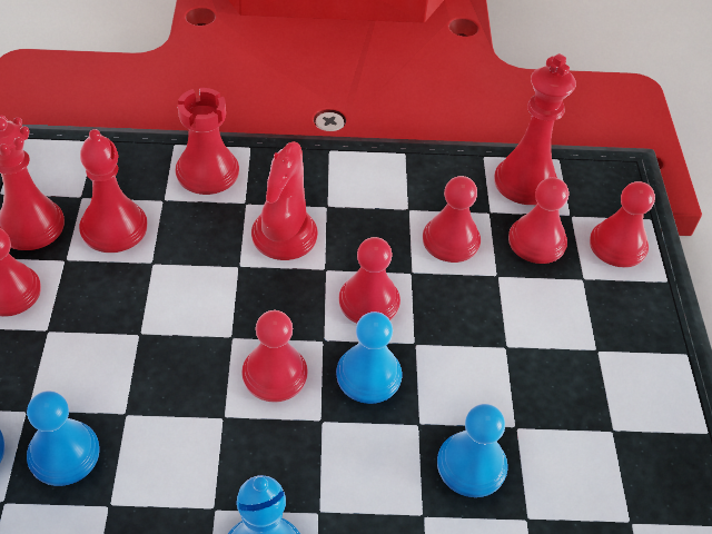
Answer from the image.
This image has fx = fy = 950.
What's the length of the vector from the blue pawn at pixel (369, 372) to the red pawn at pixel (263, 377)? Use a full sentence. Going straight from the blue pawn at pixel (369, 372) to the red pawn at pixel (263, 377) covers 2.4 centimetres.
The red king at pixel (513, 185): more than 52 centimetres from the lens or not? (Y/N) N.
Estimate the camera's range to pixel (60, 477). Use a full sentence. From the viewpoint of this photo, pixel (60, 477) is 19.5 centimetres away.
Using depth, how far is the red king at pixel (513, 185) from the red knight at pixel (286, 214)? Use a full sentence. The real-world distance between the red king at pixel (513, 185) and the red knight at pixel (286, 214) is approximately 6.4 centimetres.
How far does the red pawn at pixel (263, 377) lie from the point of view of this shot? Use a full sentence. The z-distance from the camera to the red pawn at pixel (263, 377) is 20.9 centimetres.
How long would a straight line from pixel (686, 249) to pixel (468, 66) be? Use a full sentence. The 3D distance between pixel (686, 249) and pixel (468, 66) comes to 8.9 centimetres.
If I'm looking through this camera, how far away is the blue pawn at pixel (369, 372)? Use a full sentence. The blue pawn at pixel (369, 372) appears at a camera distance of 20.9 centimetres.
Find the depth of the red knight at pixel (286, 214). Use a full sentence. The red knight at pixel (286, 214) sits 23.0 centimetres from the camera.
